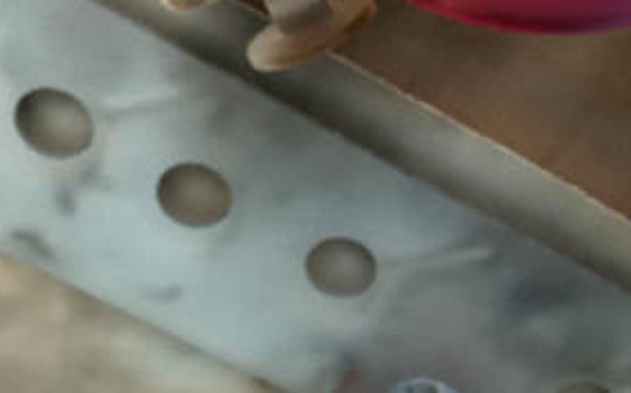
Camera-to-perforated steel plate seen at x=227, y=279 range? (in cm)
The depth is 16.5 centimetres.
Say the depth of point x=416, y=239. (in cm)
Somewhere near 15.9 centimetres.
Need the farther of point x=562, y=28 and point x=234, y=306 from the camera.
point x=234, y=306
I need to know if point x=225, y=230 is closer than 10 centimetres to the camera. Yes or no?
no
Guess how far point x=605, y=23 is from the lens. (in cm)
10.3 centimetres or so.
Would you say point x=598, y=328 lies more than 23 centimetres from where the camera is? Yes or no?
no
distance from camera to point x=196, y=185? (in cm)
16.2 centimetres, roughly.
